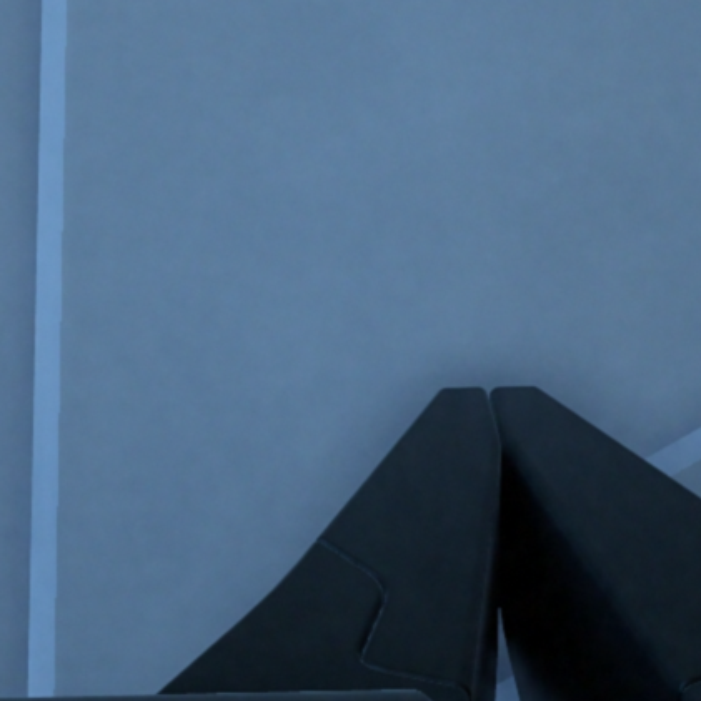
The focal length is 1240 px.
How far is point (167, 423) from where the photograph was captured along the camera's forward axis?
129 mm

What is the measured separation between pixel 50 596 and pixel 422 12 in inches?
2.92

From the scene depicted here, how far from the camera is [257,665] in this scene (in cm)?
6.2

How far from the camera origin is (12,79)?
0.135 m

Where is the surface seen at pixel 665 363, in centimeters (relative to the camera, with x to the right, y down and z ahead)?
(3.4, 0.1, 13.3)

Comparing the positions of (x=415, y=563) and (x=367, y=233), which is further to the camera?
(x=367, y=233)

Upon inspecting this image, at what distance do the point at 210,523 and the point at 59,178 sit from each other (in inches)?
1.58

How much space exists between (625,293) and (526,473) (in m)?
0.052

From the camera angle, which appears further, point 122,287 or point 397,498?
point 122,287

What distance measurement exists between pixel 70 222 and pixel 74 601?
0.130ft

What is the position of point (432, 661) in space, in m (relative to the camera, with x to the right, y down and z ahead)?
(0.004, 0.015, 0.062)

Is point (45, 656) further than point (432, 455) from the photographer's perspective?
Yes

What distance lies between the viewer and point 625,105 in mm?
137

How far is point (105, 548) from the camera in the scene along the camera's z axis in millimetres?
127

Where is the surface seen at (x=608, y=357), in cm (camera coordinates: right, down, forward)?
(2.8, 0.1, 13.3)

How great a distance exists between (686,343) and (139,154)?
0.062 metres

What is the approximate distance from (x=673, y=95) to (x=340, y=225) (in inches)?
1.56

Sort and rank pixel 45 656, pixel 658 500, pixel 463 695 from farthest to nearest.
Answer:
1. pixel 45 656
2. pixel 658 500
3. pixel 463 695

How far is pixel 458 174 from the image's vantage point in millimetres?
135

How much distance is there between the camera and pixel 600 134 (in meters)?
0.136

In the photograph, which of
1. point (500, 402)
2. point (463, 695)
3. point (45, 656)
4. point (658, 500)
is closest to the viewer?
point (463, 695)

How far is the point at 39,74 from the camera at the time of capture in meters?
0.135

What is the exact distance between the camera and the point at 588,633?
0.075 meters
